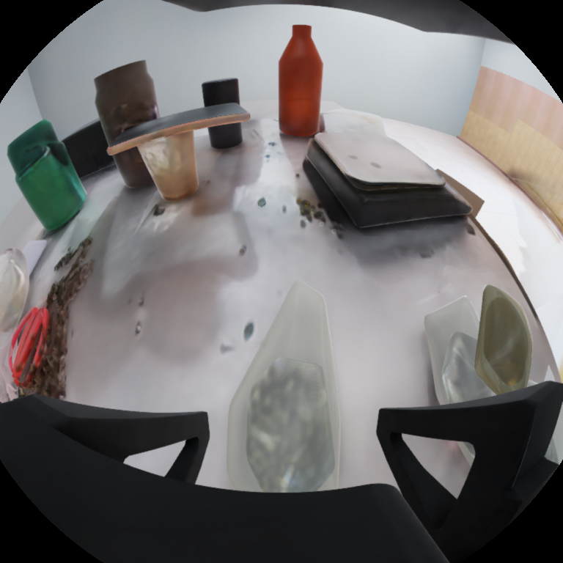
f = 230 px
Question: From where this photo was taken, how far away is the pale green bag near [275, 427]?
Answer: 0.096 meters

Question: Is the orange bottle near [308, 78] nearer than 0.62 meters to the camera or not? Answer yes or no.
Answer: yes

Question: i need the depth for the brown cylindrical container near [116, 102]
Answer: 0.170 meters

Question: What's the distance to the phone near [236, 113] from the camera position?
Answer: 0.186 meters

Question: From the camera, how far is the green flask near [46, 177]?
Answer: 0.185 meters

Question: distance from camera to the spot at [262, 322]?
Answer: 0.163 meters

